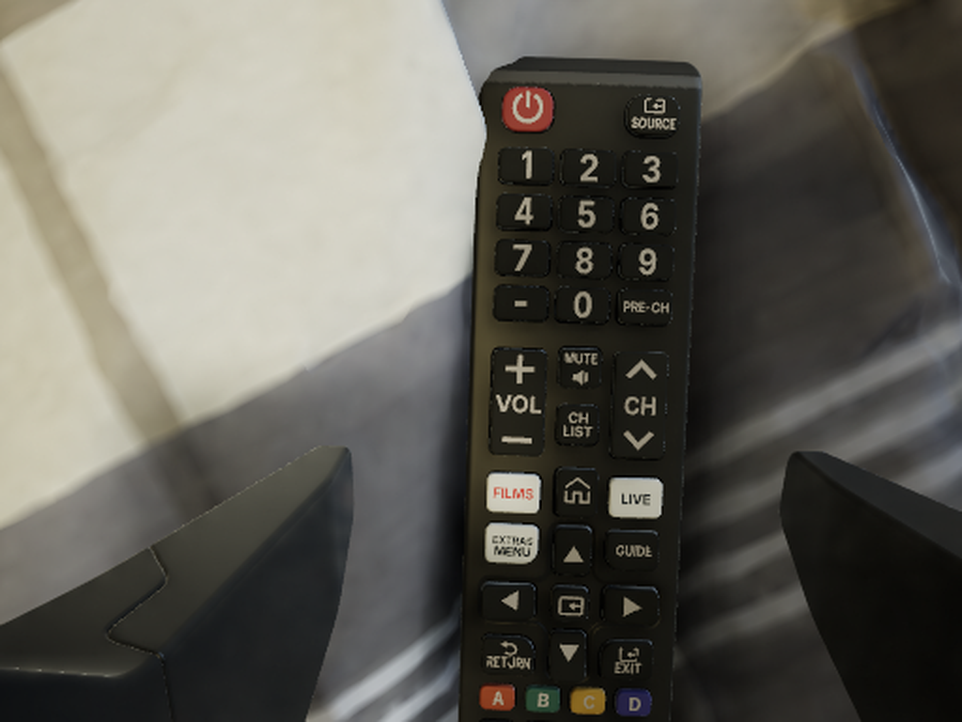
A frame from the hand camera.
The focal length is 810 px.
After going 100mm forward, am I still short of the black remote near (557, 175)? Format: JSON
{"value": false}

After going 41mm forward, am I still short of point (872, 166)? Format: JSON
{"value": true}

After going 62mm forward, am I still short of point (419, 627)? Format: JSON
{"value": false}

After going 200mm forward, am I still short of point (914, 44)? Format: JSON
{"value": false}

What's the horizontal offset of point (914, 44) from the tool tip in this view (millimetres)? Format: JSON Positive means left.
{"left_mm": -65}

